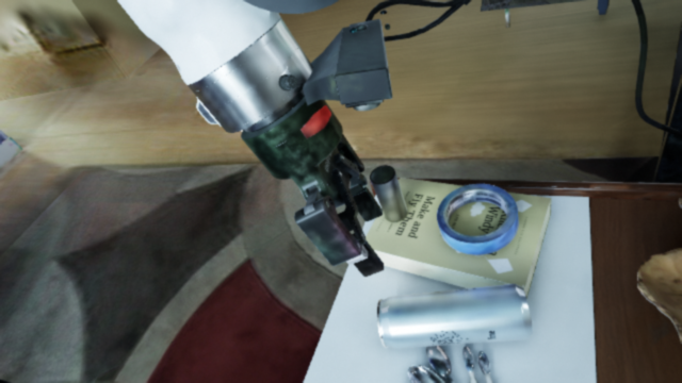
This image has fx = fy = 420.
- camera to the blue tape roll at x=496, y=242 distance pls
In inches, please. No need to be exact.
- 19 in
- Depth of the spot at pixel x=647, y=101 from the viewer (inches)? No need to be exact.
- 47 in
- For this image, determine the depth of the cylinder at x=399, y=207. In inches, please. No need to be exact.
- 22 in
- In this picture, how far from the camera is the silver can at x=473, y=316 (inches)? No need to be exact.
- 17 in
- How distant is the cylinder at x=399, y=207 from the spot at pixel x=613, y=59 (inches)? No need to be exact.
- 49 in
